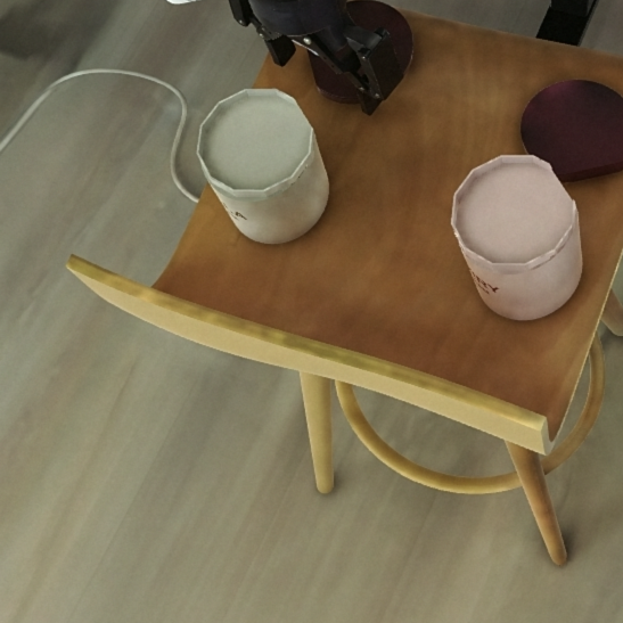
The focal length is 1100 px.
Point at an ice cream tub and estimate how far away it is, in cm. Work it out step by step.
Location: (245, 171)
Edges: (226, 98), (306, 231)
Apparent span = √((306 − 226)² + (231 − 98)²) = 155 px
Actual span ≈ 12.0 cm
Distance from the camera = focal length × actual span / apparent span = 1100 × 12.0 / 155 = 85.2 cm
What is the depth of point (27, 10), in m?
1.776
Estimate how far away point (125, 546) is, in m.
1.424
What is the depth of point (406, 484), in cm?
141.7
